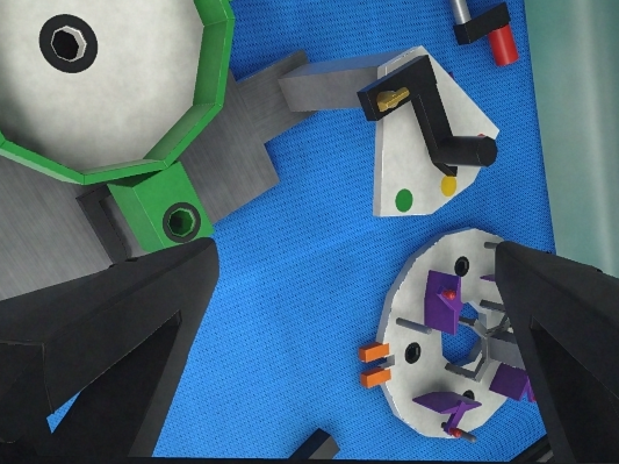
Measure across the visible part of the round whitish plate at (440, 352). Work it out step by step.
True size ≈ 12.4 cm
Endpoints: (420, 248), (457, 437)
Size in pixels = √((457 - 420)² + (437 - 248)²) = 193 px
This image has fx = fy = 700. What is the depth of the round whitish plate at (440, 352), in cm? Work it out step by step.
Depth = focal length × true size / size in pixels = 700 × 12.4 / 193 = 45.0 cm
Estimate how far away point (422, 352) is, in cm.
48.1
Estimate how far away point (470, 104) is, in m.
0.35
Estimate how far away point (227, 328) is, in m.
0.40
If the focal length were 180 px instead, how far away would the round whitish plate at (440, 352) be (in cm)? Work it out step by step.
Depth = focal length × true size / size in pixels = 180 × 12.4 / 193 = 11.6 cm
